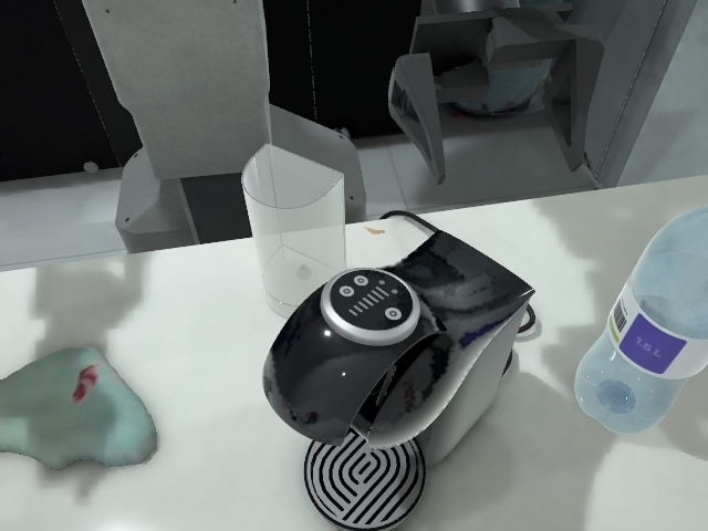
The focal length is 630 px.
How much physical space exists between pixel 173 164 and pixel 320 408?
586 mm

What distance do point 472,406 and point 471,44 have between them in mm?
302

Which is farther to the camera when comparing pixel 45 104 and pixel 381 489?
pixel 45 104

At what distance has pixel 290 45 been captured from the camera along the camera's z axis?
62.61 inches

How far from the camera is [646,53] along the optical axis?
141.0cm

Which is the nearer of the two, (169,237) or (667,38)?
(169,237)

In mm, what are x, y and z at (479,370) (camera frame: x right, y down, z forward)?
(97, 81, 484)

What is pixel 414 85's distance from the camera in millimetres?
390

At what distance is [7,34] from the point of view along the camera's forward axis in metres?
1.444

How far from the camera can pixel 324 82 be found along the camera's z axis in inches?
66.61

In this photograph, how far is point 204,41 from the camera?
0.710 meters

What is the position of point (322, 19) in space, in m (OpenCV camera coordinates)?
(-0.078, -0.610, 1.549)

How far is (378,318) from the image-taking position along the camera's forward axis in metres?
0.352

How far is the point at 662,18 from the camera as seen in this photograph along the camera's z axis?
133.9 cm

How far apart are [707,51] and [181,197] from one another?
44.59 inches

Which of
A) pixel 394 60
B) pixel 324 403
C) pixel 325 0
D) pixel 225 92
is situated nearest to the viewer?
pixel 324 403

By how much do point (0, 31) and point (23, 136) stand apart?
305 mm
